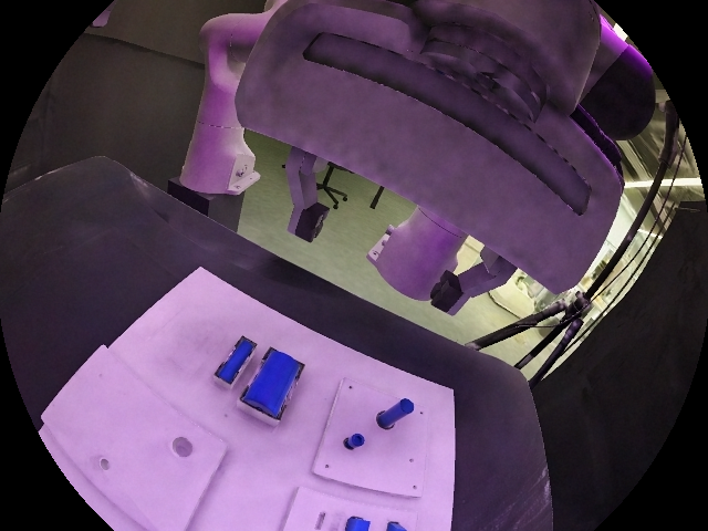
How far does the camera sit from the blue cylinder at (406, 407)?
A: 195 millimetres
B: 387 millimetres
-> A
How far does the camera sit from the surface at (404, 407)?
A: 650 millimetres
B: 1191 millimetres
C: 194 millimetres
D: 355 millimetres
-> C
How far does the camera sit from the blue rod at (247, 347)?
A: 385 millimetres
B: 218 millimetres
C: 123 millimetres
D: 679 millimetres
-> B
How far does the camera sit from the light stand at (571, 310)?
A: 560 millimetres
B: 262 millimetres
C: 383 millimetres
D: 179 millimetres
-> C
